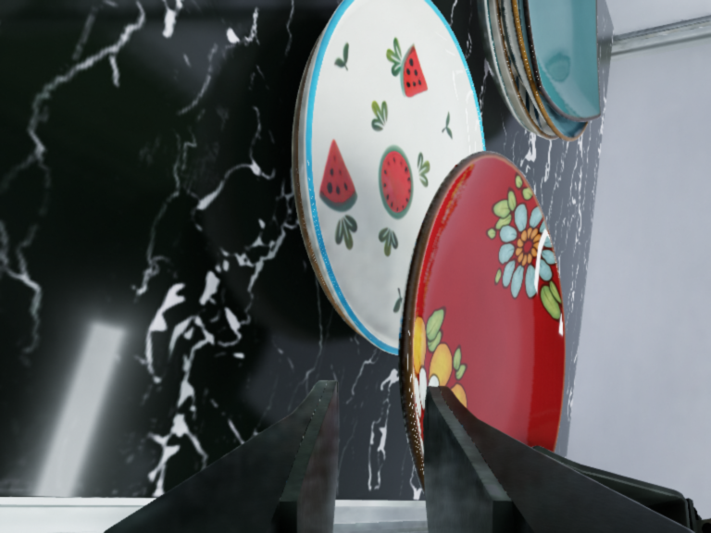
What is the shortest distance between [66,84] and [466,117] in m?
0.268

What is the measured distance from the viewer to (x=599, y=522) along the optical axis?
70 millimetres

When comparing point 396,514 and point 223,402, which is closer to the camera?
point 223,402

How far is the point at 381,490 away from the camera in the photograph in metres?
0.353

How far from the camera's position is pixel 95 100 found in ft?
0.646

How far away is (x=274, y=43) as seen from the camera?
26.8cm

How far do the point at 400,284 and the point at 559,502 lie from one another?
253 millimetres

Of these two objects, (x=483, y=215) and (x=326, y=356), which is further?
(x=326, y=356)

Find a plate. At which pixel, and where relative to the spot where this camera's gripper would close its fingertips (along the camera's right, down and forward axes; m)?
[482, 14], offset (0.089, -0.234, 0.277)

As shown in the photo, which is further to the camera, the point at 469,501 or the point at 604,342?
the point at 604,342

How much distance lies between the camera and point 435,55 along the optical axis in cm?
35.2

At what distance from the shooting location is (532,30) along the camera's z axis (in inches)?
17.42

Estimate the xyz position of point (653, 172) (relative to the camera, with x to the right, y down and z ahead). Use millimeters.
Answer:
(431, -136, 800)

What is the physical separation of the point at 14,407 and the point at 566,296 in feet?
2.045

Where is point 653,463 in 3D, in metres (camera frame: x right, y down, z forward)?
(0.366, 0.242, 0.680)

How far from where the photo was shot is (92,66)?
0.196 meters

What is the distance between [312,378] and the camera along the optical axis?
296mm

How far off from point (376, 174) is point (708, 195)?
646mm
